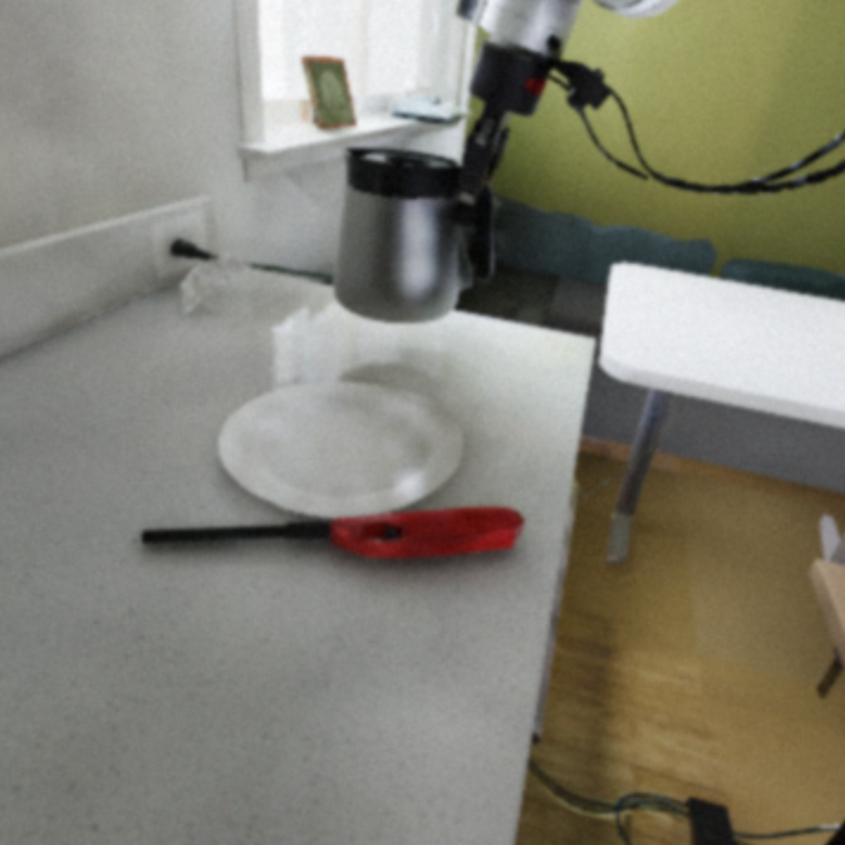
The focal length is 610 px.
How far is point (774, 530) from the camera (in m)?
2.092
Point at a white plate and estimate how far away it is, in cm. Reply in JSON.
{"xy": [414, 437], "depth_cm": 62.1}
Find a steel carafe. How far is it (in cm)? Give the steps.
Position in the image: (414, 283)
Endpoints: (339, 234), (457, 236)
Span in the image = sqrt((457 - 339)^2 + (236 - 234)^2) = 118 px
Physical span: about 13.5 cm
Depth = focal length * physical span / span in the image = 610 * 13.5 / 118 = 69.8 cm
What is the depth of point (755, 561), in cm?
194.1
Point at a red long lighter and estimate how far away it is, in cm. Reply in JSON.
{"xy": [480, 523], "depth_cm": 47.5}
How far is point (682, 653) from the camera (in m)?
1.590
